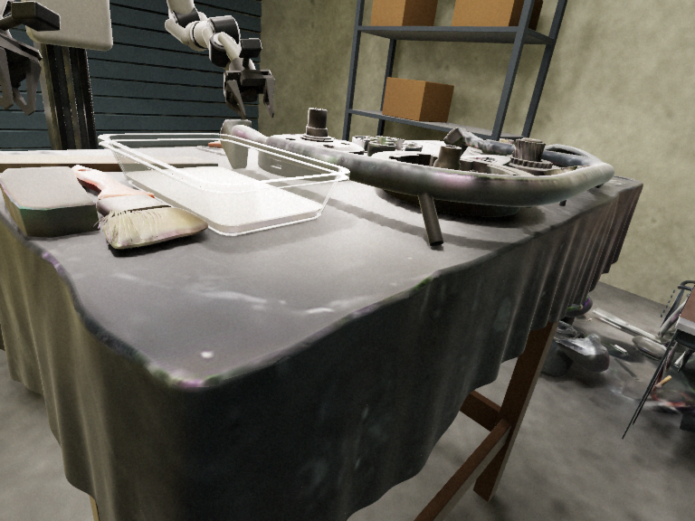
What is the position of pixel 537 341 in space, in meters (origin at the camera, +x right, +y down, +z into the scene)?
(0.364, 0.155, 0.795)

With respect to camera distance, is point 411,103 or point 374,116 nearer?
point 411,103

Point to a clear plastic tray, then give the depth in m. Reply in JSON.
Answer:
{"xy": [193, 184], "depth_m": 0.231}

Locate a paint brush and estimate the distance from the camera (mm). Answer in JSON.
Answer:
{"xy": [149, 222], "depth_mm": 236}

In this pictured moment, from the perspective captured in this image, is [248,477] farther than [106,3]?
No

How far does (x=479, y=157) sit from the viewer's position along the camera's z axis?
0.571 meters

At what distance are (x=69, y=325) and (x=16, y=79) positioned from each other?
64.9cm

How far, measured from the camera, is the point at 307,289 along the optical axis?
0.682 ft

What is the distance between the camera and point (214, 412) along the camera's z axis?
0.473ft

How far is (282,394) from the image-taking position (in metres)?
0.166

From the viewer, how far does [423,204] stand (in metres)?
0.289

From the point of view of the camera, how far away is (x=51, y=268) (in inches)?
8.05

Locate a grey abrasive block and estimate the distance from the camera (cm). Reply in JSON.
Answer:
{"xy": [48, 213], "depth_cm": 22.2}

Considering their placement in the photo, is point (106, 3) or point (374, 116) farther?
point (374, 116)

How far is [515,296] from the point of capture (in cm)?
34.8

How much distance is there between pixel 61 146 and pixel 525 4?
1.981 m

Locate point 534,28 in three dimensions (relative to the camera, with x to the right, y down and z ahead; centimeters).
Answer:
(99.1, -123.2, 219.6)

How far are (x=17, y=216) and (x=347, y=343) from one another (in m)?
0.197

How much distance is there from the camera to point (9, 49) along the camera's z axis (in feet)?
1.942

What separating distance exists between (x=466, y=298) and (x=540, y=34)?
229.3 centimetres
